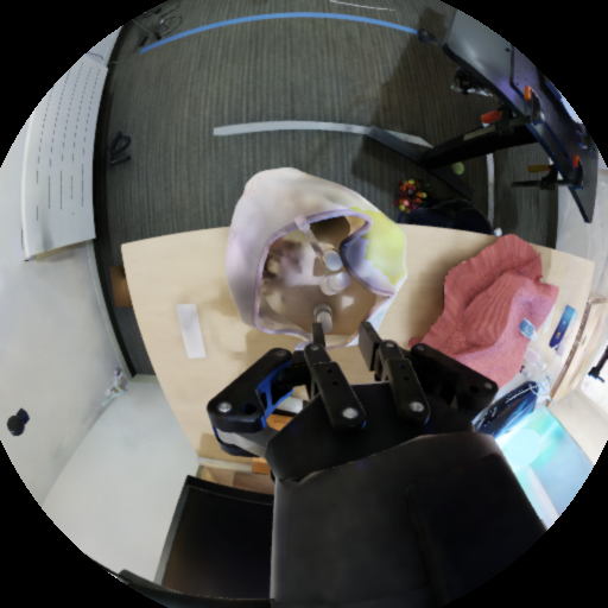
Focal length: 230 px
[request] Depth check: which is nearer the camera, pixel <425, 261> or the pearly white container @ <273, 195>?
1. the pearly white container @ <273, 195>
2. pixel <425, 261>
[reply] 1.
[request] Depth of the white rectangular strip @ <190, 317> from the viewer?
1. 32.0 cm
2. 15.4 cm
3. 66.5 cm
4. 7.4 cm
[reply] 1.
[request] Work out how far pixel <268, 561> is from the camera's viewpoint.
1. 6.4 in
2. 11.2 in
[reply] 1.
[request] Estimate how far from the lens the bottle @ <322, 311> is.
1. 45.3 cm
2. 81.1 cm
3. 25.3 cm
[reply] 3.
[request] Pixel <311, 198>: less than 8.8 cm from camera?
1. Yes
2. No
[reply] 2.
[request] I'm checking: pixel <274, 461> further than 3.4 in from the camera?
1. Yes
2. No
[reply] 2.
